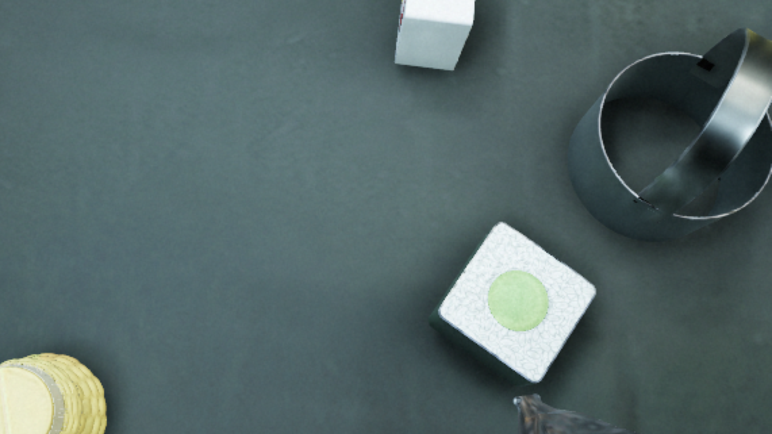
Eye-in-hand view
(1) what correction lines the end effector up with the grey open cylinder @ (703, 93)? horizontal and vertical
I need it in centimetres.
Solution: right by 13.8 centimeters, up by 2.5 centimeters
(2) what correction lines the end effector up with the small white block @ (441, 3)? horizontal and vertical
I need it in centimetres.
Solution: right by 4.7 centimeters, up by 5.6 centimeters
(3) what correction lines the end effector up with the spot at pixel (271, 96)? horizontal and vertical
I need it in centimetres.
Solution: left by 0.8 centimeters, up by 2.1 centimeters
